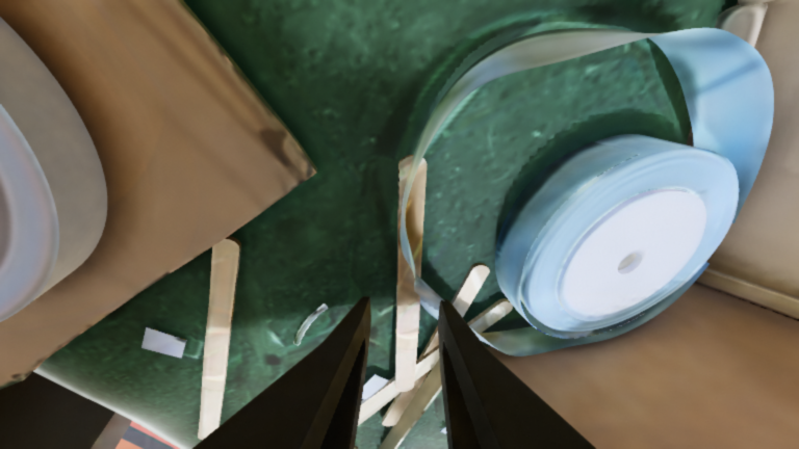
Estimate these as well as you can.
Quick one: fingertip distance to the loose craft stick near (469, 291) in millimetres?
34 mm.
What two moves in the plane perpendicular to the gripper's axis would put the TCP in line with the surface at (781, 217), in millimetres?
141 mm to the right, then 34 mm up.
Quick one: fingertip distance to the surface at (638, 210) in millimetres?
88 mm.
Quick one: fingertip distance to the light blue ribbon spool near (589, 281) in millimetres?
73 mm.
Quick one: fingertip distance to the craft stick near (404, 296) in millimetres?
8 mm.
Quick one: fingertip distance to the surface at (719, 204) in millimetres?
122 mm.
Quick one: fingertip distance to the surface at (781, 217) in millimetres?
146 mm.
